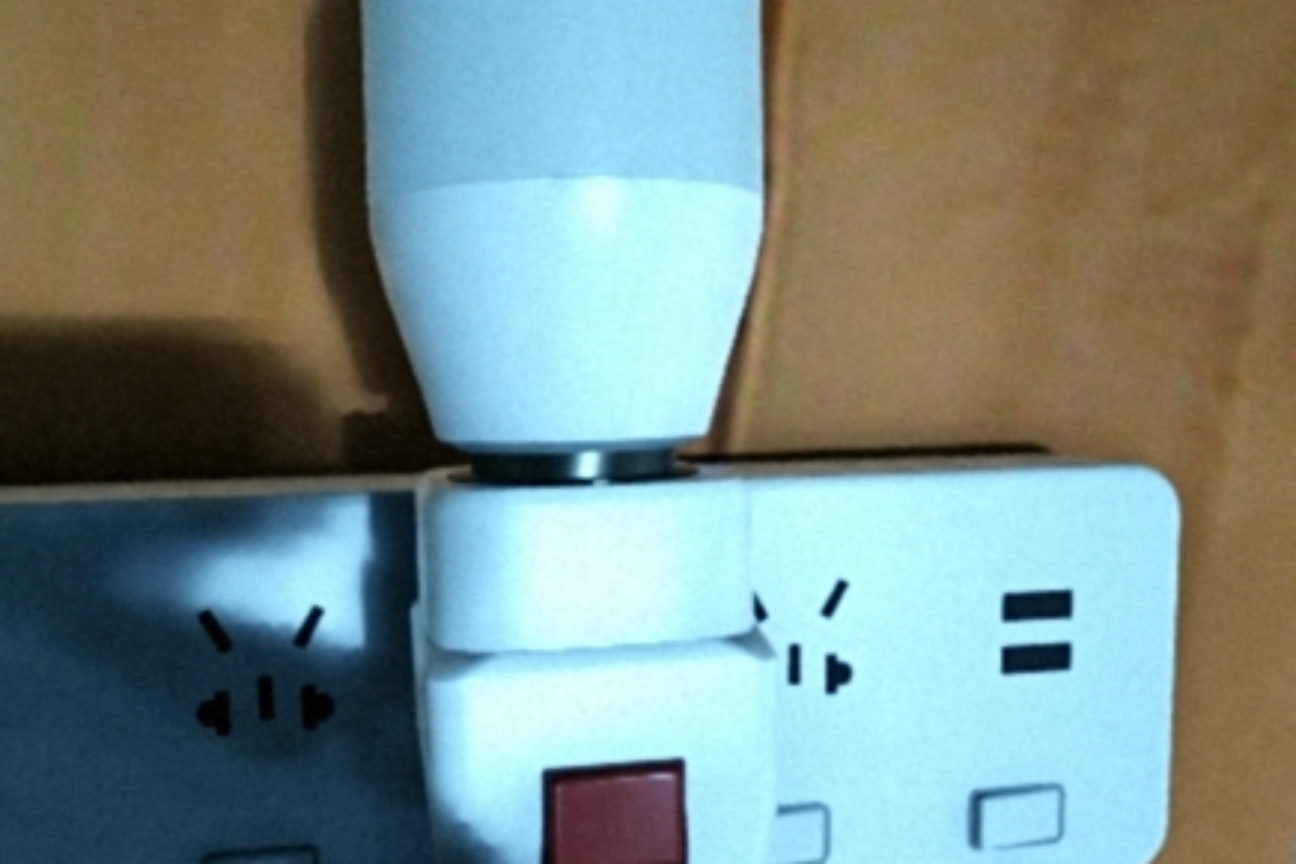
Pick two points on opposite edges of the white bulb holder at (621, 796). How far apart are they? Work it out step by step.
Real size ≈ 4.0 cm
Edge pixels: (417, 709), (779, 709)
Size in the image = 779 - 417 = 362 px
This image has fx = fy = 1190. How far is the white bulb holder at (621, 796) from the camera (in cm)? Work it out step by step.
Depth = focal length * real size / size in the image = 1190 * 4.0 / 362 = 13.1 cm
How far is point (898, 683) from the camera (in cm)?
19.6
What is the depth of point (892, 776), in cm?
19.8
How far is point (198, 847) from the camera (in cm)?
17.9
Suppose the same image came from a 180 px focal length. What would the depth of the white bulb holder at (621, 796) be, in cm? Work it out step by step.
Depth = focal length * real size / size in the image = 180 * 4.0 / 362 = 2.0 cm
